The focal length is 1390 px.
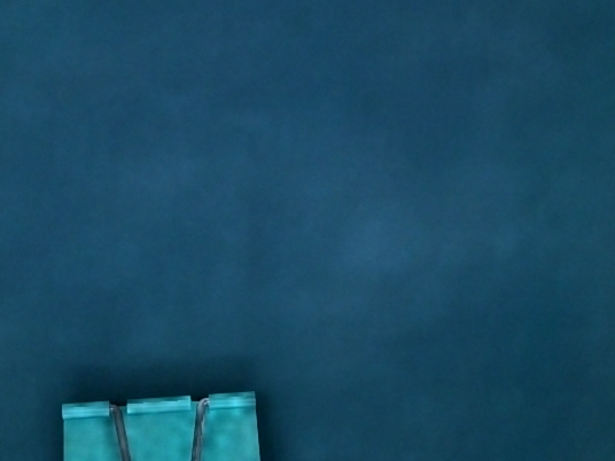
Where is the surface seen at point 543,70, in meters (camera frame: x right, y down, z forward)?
(0.038, -0.026, 0.228)

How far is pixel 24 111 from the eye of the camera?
0.222m

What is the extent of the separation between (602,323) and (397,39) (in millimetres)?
59

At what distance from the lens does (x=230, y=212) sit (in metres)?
0.228

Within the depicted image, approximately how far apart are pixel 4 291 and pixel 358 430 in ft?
0.210

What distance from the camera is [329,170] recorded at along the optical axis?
0.228 metres

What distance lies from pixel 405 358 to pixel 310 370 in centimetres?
1.6

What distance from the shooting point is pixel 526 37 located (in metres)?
0.227

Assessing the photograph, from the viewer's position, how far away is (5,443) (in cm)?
23.1

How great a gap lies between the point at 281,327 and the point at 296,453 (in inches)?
0.88

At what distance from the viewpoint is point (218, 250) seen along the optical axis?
0.229 meters

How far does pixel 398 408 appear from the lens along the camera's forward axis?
23.6 cm

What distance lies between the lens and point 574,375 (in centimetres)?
23.8

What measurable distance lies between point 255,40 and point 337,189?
28mm

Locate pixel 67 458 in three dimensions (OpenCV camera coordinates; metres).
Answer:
(-0.039, 0.037, 0.222)

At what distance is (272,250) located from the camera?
0.229 meters

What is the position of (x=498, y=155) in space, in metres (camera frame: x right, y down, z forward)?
(0.031, -0.012, 0.230)
